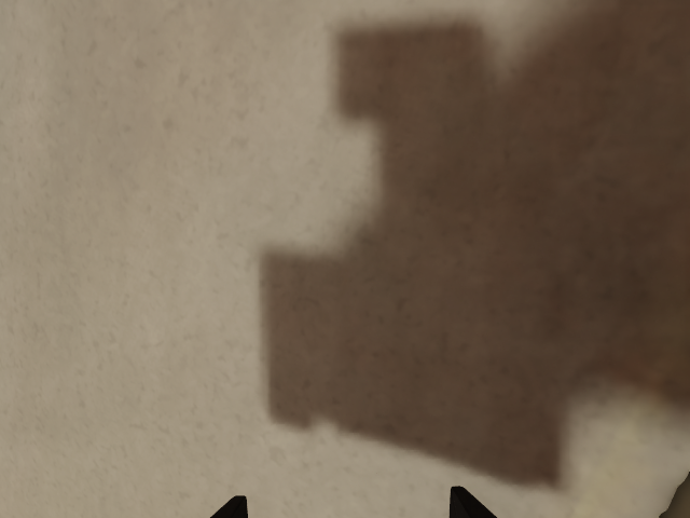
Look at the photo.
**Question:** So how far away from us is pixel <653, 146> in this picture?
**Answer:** It's 10.3 cm away.

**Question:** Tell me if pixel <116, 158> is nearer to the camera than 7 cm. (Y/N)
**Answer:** N

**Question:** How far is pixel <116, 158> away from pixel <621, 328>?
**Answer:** Roughly 19.5 cm in a straight line.

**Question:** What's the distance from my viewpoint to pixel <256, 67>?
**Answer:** 14.0 cm from the camera.

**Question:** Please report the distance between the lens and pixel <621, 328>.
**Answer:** 11.2 cm, roughly.

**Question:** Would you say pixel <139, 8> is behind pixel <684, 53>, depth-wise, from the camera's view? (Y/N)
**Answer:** Y

